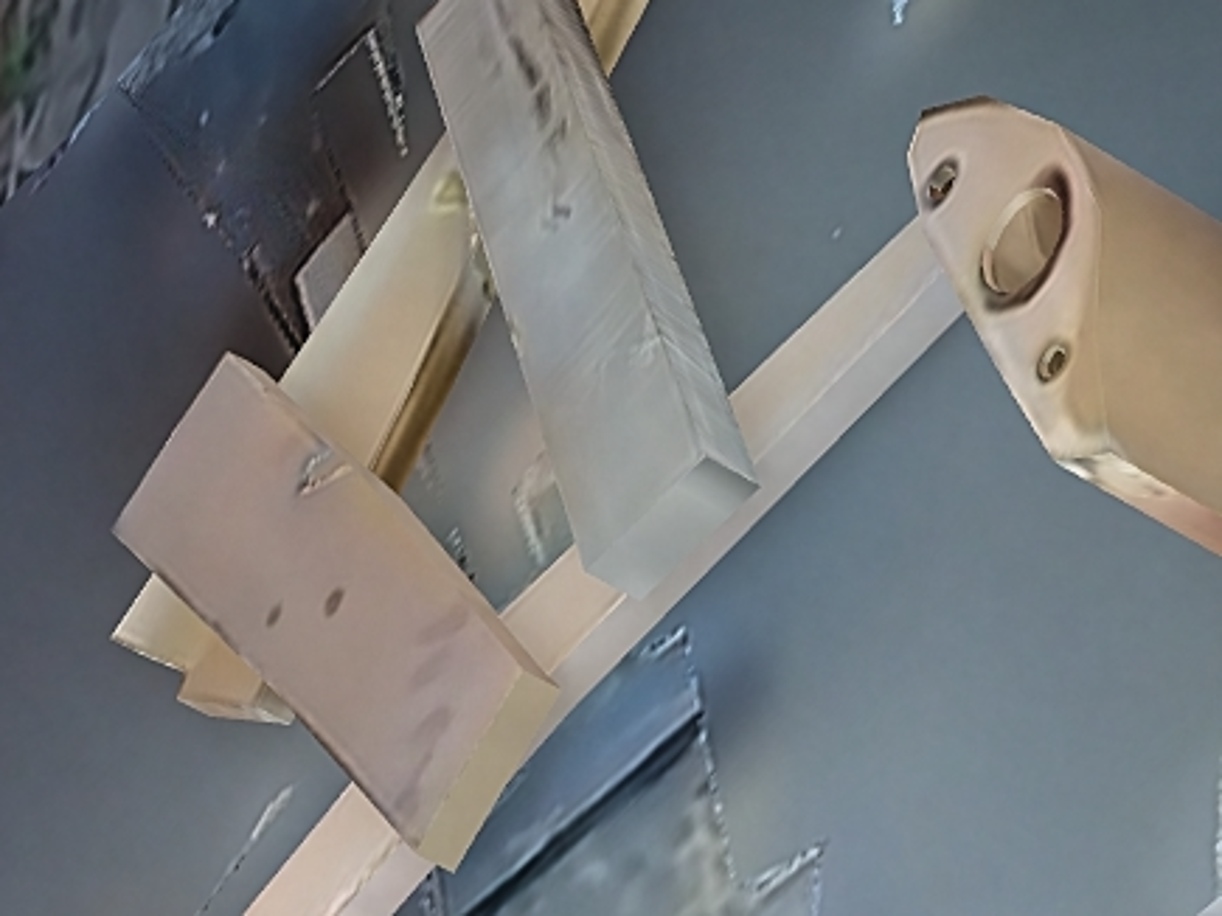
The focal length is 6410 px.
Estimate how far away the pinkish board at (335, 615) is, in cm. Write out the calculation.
Physical size ≈ 6.7 cm
Edges: (265, 682), (426, 530)
Size in pixels = sqrt((426 - 265)^2 + (682 - 530)^2) = 221 px
Distance from the camera = focal length * physical size / size in pixels = 6410 * 6.7 / 221 = 194.3 cm
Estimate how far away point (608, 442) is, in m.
1.767
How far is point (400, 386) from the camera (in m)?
1.914
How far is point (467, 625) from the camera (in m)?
1.798
